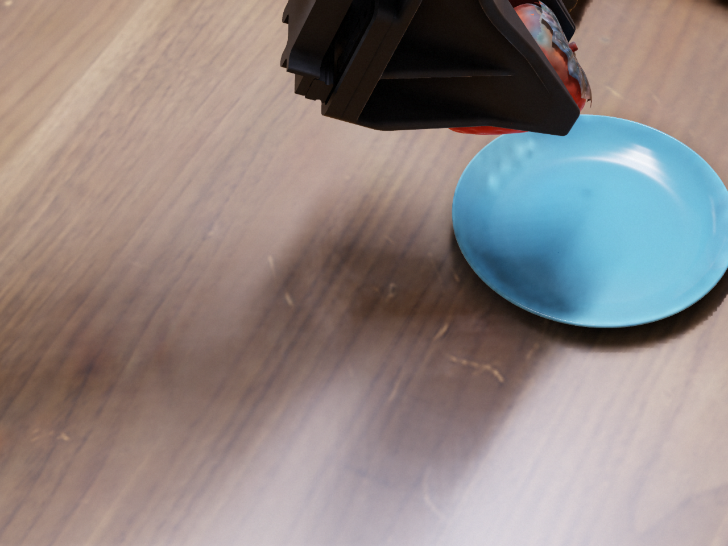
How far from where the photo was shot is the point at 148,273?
90.6 cm

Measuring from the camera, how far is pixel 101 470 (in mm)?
851

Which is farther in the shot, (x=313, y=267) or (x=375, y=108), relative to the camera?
(x=313, y=267)

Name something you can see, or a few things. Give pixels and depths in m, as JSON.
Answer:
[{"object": "blue plate", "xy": [612, 261], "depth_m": 0.912}]

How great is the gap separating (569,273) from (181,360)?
0.138 m

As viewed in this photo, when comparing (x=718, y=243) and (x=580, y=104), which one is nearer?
(x=580, y=104)

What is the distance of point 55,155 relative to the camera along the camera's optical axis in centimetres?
94.1

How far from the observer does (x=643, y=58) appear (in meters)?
0.982

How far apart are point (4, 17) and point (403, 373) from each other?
0.731 ft

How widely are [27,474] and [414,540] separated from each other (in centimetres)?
12.7

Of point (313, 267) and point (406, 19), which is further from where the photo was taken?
point (313, 267)

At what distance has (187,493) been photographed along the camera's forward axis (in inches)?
33.30

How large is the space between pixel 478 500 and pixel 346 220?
127 mm

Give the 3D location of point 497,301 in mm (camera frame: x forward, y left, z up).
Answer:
(903, -46, -10)

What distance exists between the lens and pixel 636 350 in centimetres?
89.0

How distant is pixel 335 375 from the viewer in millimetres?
879

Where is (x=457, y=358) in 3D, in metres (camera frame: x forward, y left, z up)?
(0.886, -0.031, -0.029)

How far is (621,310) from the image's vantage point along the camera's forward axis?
89.7 centimetres
